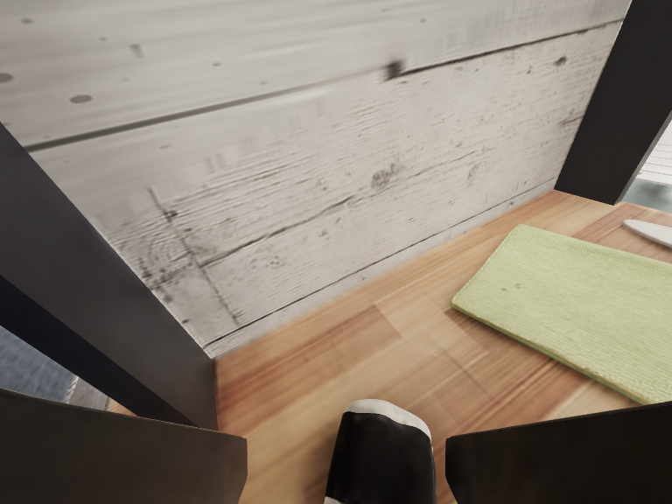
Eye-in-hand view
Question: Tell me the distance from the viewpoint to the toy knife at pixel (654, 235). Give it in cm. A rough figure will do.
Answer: 16

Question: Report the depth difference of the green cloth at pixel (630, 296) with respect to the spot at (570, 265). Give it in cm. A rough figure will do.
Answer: -2

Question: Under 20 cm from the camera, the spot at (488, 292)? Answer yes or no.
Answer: yes

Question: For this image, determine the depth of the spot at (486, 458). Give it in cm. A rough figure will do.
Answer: 5

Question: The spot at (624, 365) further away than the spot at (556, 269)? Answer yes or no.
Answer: no

